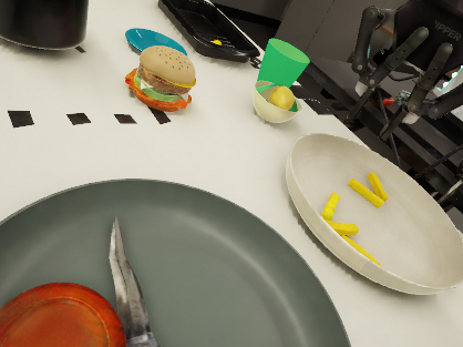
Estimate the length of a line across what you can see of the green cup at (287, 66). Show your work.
Real span ≈ 6.9 cm
Opposite edges: (262, 58), (302, 71)
Apparent span = √((302 − 262)² + (71 − 58)²) = 42 px
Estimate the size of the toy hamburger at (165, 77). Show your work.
Real span ≈ 7.6 cm
Opposite edges: (147, 105), (182, 53)
Apparent span = √((182 − 147)² + (105 − 53)²) = 63 px
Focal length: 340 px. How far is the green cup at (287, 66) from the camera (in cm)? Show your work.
Depth = focal length × real span ÷ apparent span = 340 × 6.9 ÷ 42 = 55.9 cm
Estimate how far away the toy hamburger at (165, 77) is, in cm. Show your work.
Depth = focal length × real span ÷ apparent span = 340 × 7.6 ÷ 63 = 41.0 cm
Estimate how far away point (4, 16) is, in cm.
35.9
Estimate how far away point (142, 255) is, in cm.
26.3
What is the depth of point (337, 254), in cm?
34.5
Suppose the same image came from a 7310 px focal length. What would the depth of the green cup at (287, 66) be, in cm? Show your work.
Depth = focal length × real span ÷ apparent span = 7310 × 6.9 ÷ 42 = 1200.9 cm
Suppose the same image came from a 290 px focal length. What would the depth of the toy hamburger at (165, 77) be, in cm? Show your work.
Depth = focal length × real span ÷ apparent span = 290 × 7.6 ÷ 63 = 35.0 cm
